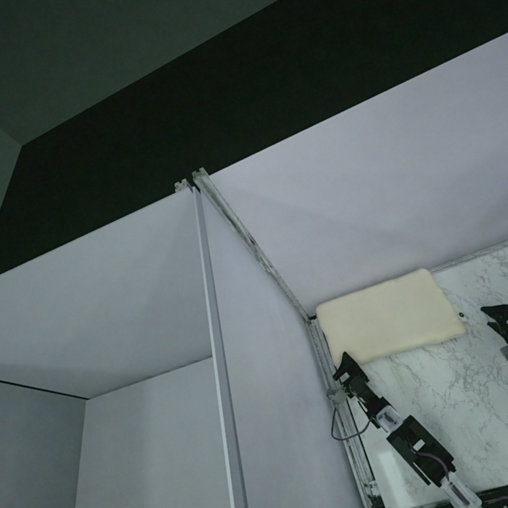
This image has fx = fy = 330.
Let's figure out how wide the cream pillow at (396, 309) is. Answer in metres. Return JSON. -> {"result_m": 0.27}
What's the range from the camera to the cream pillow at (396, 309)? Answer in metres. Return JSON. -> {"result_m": 1.30}
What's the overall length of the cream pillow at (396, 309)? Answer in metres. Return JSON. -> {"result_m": 0.48}
